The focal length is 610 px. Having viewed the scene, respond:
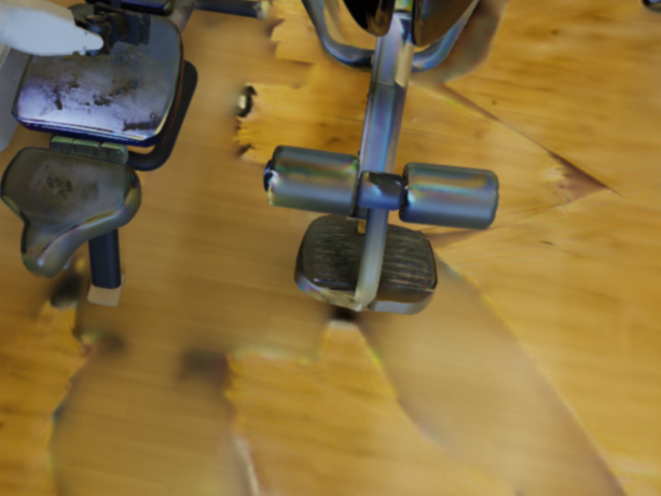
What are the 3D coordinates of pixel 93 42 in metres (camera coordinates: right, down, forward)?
(-0.481, -0.416, 1.238)

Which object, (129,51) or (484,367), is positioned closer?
(129,51)

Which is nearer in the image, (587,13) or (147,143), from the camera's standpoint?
(147,143)

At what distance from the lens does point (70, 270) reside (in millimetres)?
1816

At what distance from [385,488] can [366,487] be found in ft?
0.17

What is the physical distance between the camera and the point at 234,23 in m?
2.14

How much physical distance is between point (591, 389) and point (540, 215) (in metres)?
0.55

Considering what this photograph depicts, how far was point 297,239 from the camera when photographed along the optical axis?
1881 millimetres

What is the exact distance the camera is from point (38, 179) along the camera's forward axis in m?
1.43

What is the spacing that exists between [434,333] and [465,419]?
255mm

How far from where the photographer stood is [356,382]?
68.71 inches

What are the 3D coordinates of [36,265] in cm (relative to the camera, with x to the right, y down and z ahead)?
(-64.4, 3.9, 134.0)

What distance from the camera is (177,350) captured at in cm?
175.1

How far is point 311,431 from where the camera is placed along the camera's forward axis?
1.69 metres

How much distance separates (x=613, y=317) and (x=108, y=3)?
1.69m

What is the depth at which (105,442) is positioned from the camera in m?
1.66

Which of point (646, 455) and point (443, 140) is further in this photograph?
point (443, 140)
